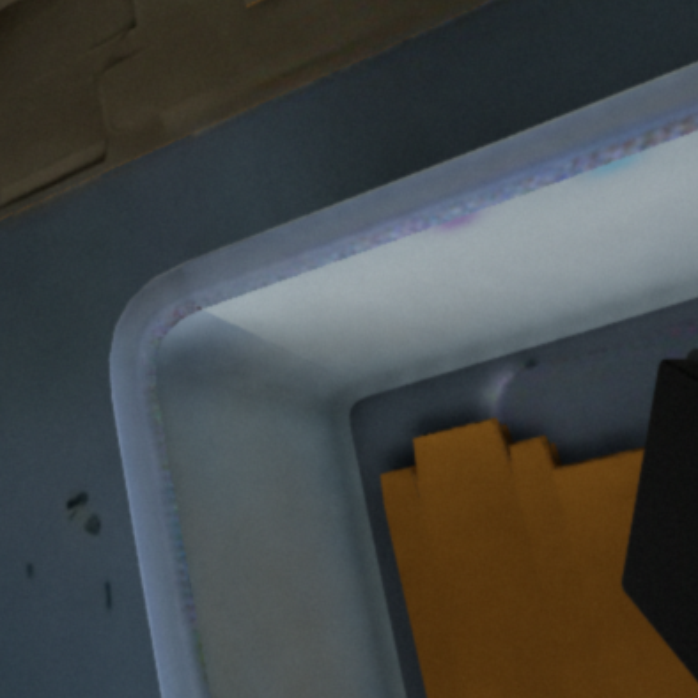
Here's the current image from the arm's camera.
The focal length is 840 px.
In this image, the depth of point (66, 39) is roughly 13 inches.
Point (532, 532) is at a depth of 9 inches.
Measured from the camera, point (346, 562) is 9 inches away.
The actual distance between point (346, 562) and point (496, 442) is close to 2 inches.
The distance from the camera to point (681, 672) comes out to 8 inches.
